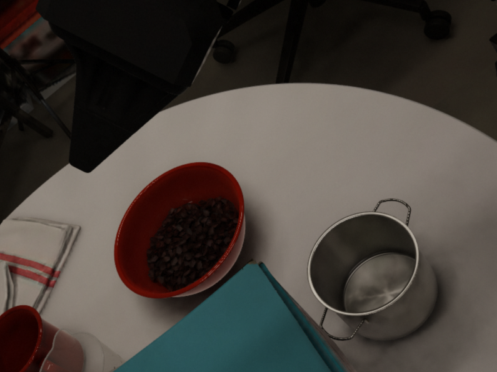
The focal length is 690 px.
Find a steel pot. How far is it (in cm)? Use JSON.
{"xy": [376, 276], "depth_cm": 63.4}
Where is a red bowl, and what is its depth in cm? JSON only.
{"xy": [202, 177], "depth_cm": 77.0}
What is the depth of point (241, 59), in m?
2.08
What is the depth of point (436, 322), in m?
0.58
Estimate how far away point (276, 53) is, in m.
2.00
